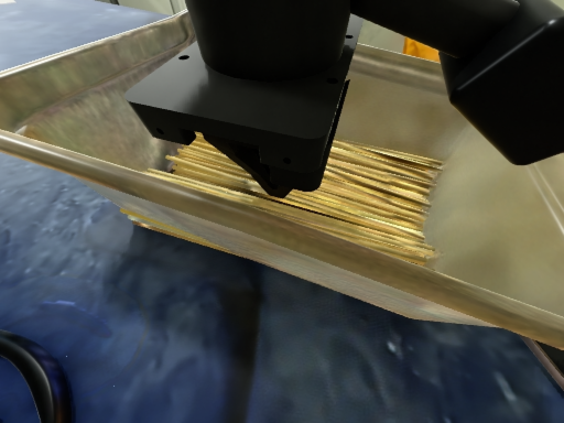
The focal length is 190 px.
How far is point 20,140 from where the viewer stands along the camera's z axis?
0.07 m

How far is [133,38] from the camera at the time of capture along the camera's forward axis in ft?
0.44

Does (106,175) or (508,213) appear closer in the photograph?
(106,175)

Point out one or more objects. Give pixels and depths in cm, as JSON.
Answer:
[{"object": "black handled scissors", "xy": [21, 349], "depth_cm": 10.6}]

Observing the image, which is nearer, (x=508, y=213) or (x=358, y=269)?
(x=358, y=269)

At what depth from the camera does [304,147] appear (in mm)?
50

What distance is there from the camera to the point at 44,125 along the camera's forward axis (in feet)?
0.34

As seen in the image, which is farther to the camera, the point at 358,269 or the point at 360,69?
the point at 360,69

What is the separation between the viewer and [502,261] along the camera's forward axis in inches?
4.15

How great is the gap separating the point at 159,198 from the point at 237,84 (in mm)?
45

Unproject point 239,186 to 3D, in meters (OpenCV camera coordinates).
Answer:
(-0.039, -0.023, 0.173)

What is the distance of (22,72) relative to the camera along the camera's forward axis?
0.307 feet

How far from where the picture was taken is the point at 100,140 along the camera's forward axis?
129mm

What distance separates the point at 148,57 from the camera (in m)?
0.15

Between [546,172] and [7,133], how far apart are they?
252mm

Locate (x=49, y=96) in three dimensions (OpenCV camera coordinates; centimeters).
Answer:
(-12.9, -6.4, 10.4)

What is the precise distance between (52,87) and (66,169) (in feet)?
0.28

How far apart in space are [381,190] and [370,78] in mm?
95
